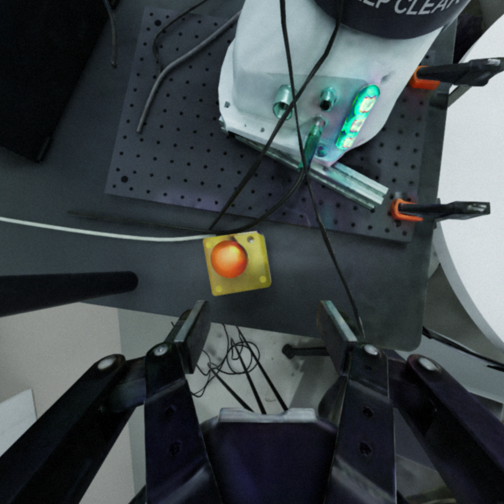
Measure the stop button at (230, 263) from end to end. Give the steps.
Real size ≈ 7.5 cm
Endpoints: (207, 267), (267, 257)
Size in the image = √((267 - 207)² + (267 - 257)²) = 61 px
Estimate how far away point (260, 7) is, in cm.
15.8
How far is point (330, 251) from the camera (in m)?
0.177
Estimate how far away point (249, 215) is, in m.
0.264
